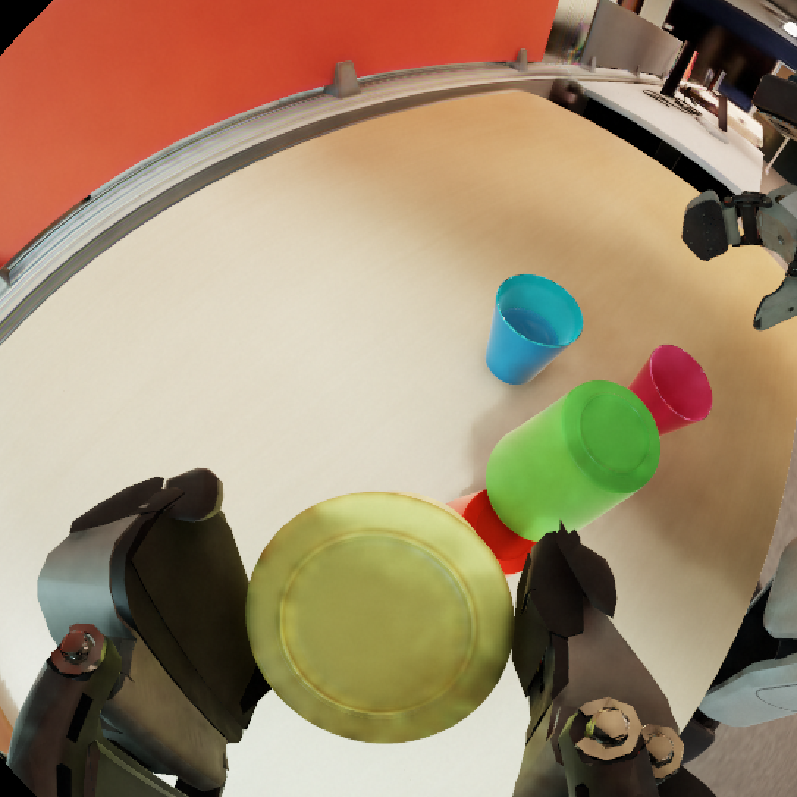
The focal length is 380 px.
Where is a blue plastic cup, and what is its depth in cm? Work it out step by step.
Position in the image: (521, 300)
Opposite edges: (526, 383), (545, 277)
Span in the image = √((545 - 526)² + (383 - 277)²) = 108 px
Real span ≈ 9.6 cm
Depth = focal length · real span / span in the image = 380 · 9.6 / 108 = 33.8 cm
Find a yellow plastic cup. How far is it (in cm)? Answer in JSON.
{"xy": [350, 655], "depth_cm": 6.0}
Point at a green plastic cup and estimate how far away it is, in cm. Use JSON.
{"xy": [590, 452], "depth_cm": 14.5}
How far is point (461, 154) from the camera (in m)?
0.534
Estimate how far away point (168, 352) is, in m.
0.319
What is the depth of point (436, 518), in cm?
7.0
